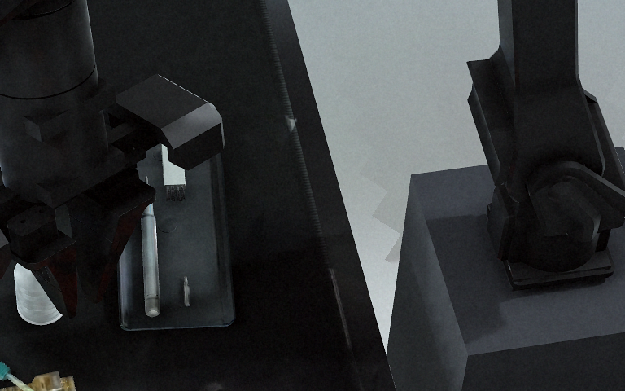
Q: Is the silver precision screwdriver seen at (x=150, y=237) or the spot at pixel (x=64, y=128) the nearer one?
A: The spot at pixel (x=64, y=128).
Q: So how far is the white brush seen at (x=176, y=179) from the spot at pixel (x=618, y=377)? Answer in feet.
A: 1.0 ft.
Q: How far does the teal swab stick seen at (x=5, y=375) lie from the point of view of this shot? Answer in feet.
A: 3.9 ft.
Q: Check whether the distance from the camera to the spot at pixel (x=618, y=377) exceeds 3 ft. Answer yes or no.
A: Yes.
Q: Find the distance between the spot at pixel (x=621, y=321) and the camera. Answer in feet.
A: 4.1 ft.
Q: depth from camera for the spot at pixel (x=106, y=50)
Answer in feet.
A: 4.4 ft.
